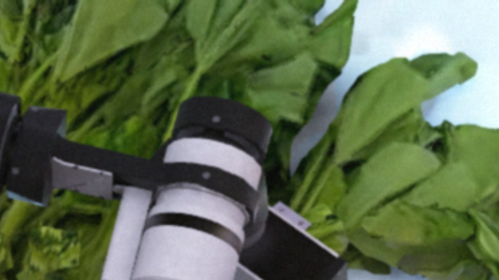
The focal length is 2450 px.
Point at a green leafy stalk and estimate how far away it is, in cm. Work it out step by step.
Pixel: (374, 113)
Edges: (376, 274), (381, 63)
Span in the image = √((381 − 376)² + (274 − 63)²) = 211 px
True span ≈ 14.9 cm
Depth = focal length × true span / span in the image = 2450 × 14.9 / 211 = 173.0 cm
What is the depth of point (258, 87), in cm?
168.4
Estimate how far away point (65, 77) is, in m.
1.631
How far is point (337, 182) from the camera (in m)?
1.677
